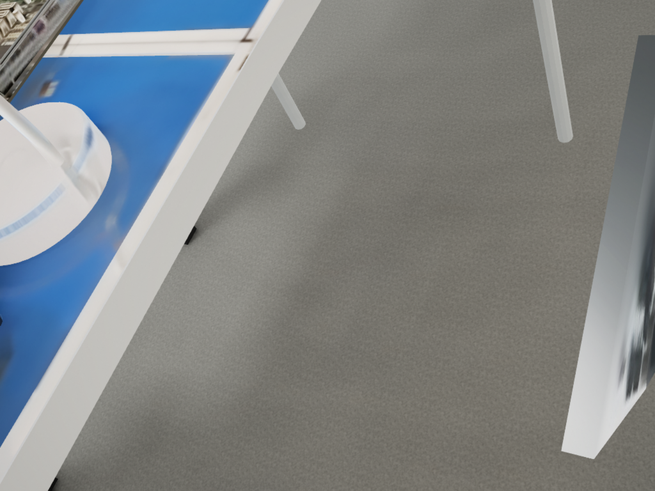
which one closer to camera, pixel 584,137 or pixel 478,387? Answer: pixel 478,387
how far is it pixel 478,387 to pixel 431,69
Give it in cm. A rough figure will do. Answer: 67
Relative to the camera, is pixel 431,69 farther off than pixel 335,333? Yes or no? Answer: Yes.
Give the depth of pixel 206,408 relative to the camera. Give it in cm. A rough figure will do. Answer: 116
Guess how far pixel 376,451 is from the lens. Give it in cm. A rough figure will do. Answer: 102
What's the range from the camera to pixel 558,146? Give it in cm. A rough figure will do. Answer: 120
